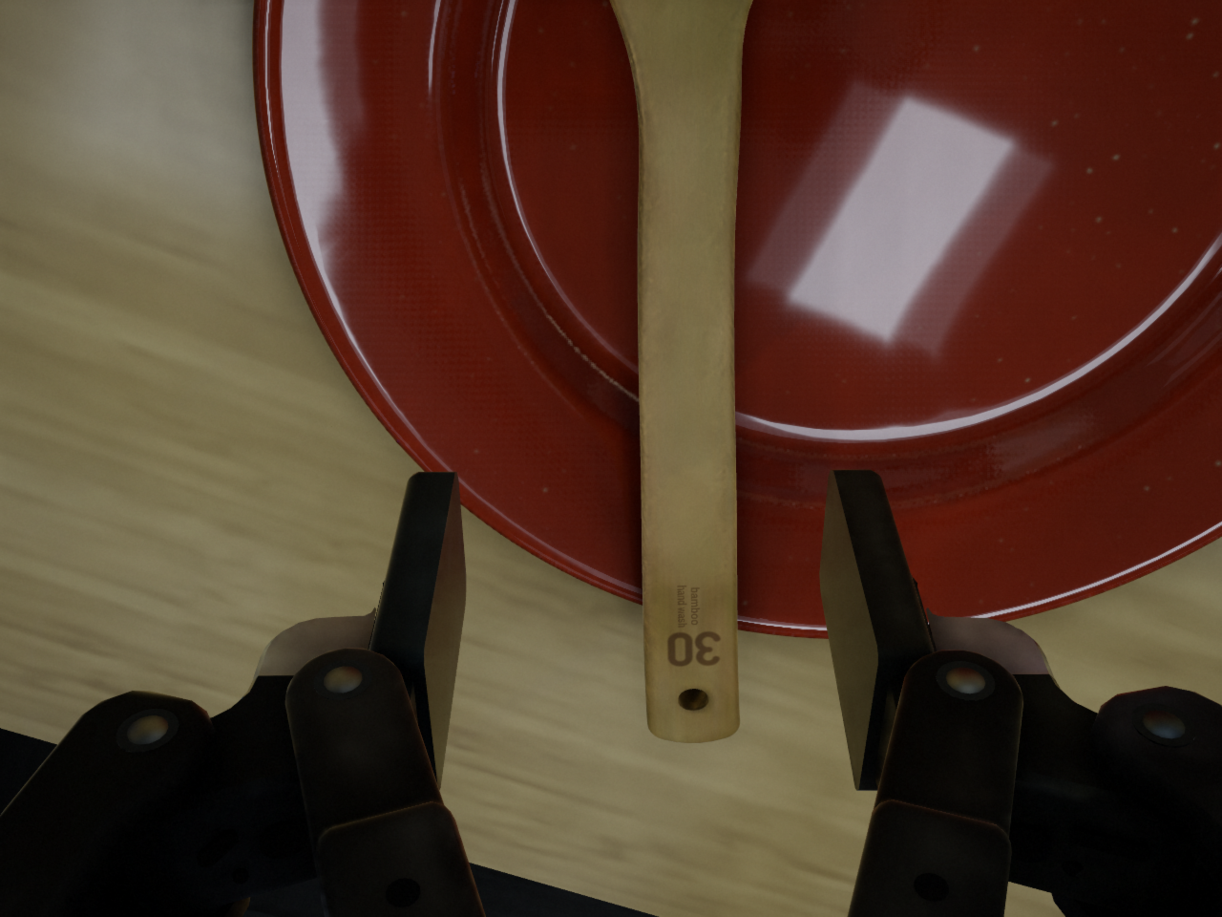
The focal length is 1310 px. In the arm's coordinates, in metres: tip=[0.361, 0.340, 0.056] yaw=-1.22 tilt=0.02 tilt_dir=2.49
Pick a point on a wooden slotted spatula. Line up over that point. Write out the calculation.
Wooden slotted spatula: at (702, 110)
Going straight down, the gripper lands at: (640, 233)
Error right in the picture ≈ 0.010 m
Error up in the picture ≈ 0.025 m
Picture right, in the arm's axes = (cos(yaw), sin(yaw)) = (cos(-1.22), sin(-1.22)) = (0.344, -0.939)
Picture up, in the arm's axes = (-sin(yaw), cos(yaw)) = (0.939, 0.344)
Move = error right * picture right + error up * picture up = 0.010 * (0.344, -0.939) + 0.025 * (0.939, 0.344) = (0.027, -0.001) m
Target = tip + move = (0.361, 0.340) + (0.027, -0.001) = (0.388, 0.339) m
Distance to move = sqrt(0.027^2 + (-0.001)^2) = 0.027 m
Lined up before the move (within 0.02 m)? 0.027 >= 0.02, so no
